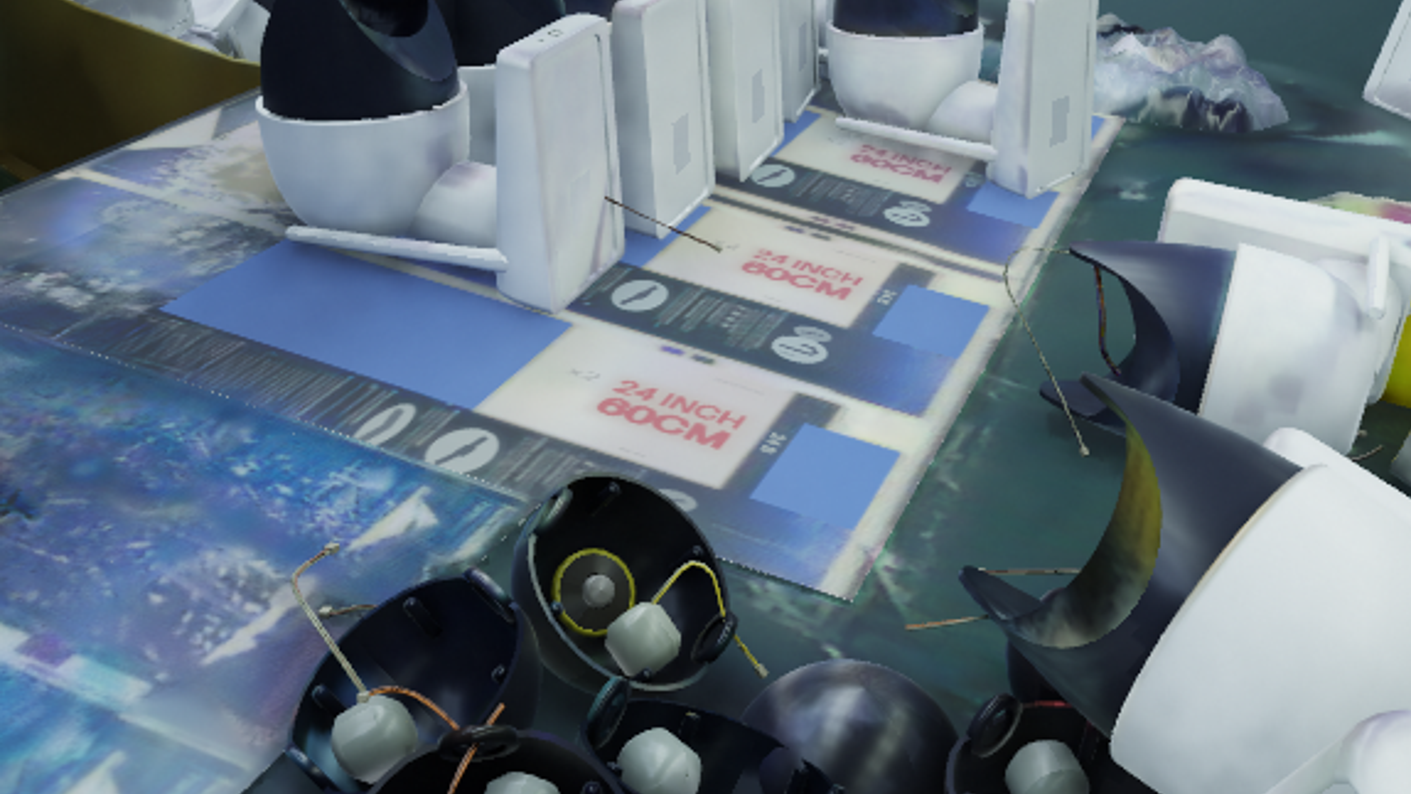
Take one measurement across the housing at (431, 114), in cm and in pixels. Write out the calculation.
True size ≈ 20.1 cm
Opposite edges: (261, 67), (619, 167)
Size in the image = √((619 - 261)² + (167 - 67)²) = 372 px
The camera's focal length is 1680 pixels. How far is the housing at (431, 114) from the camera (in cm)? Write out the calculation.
Distance = focal length · true size / size in the image = 1680 · 20.1 / 372 = 90.8 cm
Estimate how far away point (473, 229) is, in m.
0.924
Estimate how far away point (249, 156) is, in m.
1.037
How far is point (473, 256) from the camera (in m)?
0.904
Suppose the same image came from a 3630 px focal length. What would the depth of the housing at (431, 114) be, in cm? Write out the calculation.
Distance = focal length · true size / size in the image = 3630 · 20.1 / 372 = 196.1 cm
